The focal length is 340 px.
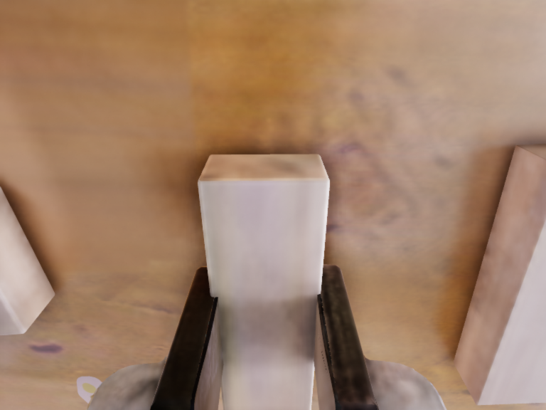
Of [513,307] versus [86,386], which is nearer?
[513,307]

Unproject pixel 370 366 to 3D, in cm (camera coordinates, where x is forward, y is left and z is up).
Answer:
(6.2, -1.8, -2.9)

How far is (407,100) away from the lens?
0.075 metres

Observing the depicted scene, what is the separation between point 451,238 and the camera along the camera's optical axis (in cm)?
9.2

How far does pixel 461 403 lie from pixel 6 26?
0.172 meters

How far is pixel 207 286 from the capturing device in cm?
7.8

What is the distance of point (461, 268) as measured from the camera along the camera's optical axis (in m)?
0.097

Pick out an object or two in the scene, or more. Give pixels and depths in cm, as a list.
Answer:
- wooden block [266, 208]: 6.5 cm

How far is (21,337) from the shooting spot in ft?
0.355

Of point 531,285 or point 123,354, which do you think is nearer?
point 531,285

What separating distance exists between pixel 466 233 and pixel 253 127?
63 millimetres

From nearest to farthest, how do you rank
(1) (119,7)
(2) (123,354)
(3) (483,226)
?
(1) (119,7) → (3) (483,226) → (2) (123,354)

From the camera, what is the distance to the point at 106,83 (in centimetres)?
7.3

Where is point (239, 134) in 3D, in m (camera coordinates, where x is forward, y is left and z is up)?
(0.078, 0.008, 0.016)

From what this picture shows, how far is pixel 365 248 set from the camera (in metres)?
0.093

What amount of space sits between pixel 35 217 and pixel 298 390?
0.082 meters

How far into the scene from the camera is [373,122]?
0.077 m
